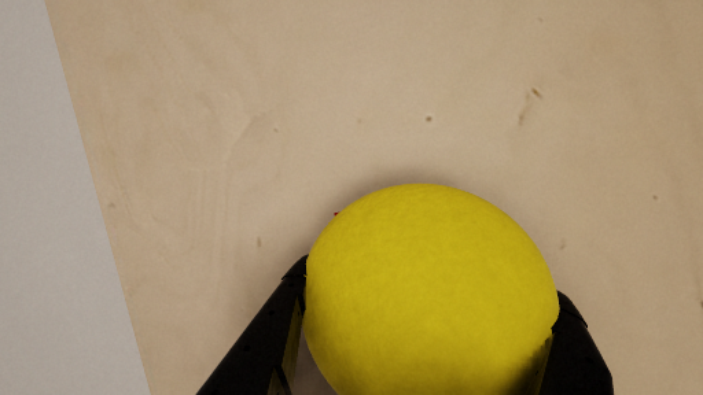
**Question:** Point (371, 92) vs the yellow ball @ (492, 312): is the first one farther from the camera?
**Answer:** yep

**Question:** Point (368, 222) vs point (272, 255): is the first one farther from the camera?
**Answer:** nope

**Question:** Point (121, 28) vs point (45, 232): is the first one farther from the camera?
**Answer:** nope

**Question:** Report the depth value at point (128, 58). (Unit: centimetres) Roughly is fine.
**Answer:** approx. 11 cm

